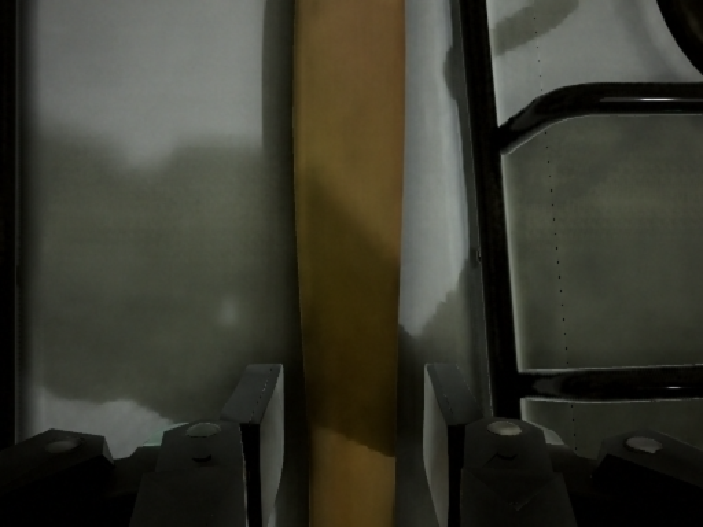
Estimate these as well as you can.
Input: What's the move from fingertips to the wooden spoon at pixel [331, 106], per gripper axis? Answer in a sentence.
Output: The wooden spoon is 0.5 centimeters left, 6.5 centimeters up and 1.1 centimeters forward.
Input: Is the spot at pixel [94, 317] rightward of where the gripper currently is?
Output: no
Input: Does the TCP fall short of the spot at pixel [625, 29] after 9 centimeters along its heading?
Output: no
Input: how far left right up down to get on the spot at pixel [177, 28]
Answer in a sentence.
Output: Slide 4.1 centimeters left and 8.4 centimeters up.
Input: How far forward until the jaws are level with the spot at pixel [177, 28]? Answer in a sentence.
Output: The spot at pixel [177, 28] is 2.5 centimeters ahead.
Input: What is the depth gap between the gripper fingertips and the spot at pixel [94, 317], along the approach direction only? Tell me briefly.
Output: Approx. 0.5 centimeters.
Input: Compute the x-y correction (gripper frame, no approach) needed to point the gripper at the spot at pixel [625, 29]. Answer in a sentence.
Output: Move 7.8 centimeters right and 9.1 centimeters up.
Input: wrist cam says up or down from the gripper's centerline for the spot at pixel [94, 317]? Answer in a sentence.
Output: Go up.
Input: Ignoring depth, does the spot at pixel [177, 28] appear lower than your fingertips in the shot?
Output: No.
